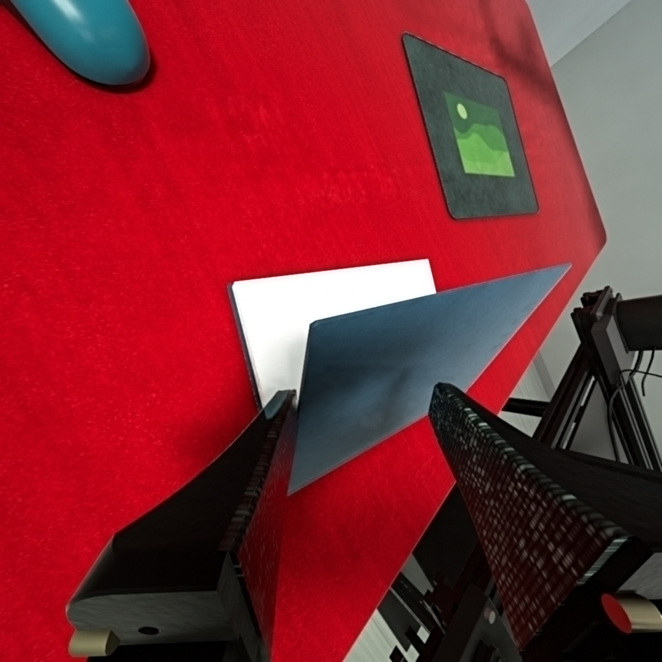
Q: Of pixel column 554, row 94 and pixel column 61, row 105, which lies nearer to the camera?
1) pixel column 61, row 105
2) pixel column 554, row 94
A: 1
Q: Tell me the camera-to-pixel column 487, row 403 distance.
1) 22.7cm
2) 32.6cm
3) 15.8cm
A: 2
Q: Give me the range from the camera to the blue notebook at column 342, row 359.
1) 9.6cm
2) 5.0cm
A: 1
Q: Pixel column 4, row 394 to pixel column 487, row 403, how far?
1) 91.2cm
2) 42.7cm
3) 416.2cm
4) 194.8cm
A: 2
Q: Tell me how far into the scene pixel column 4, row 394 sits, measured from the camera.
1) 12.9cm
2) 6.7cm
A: 1
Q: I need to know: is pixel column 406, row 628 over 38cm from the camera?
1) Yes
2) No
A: 1
